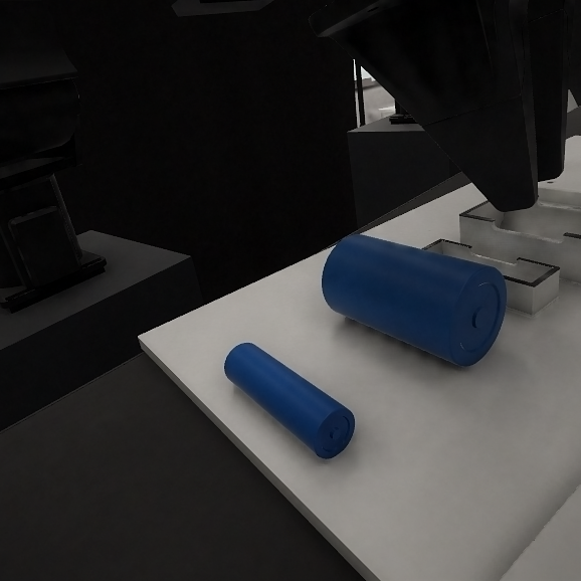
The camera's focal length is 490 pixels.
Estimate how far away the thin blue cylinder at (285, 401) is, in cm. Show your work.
Real span: about 1.5 cm
Opposite edges: (272, 417), (305, 379)
Apparent span = sqrt((305 - 272)^2 + (417 - 379)^2) = 50 px
Depth = focal length * real span / apparent span = 490 * 1.5 / 50 = 14.7 cm
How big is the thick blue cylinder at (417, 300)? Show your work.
Real span: about 6.5 cm
Opposite edges: (321, 277), (502, 322)
Apparent span = sqrt((502 - 321)^2 + (322 - 277)^2) = 187 px
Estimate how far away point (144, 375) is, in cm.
19.6
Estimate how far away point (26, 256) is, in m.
0.272
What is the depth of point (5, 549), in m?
0.132
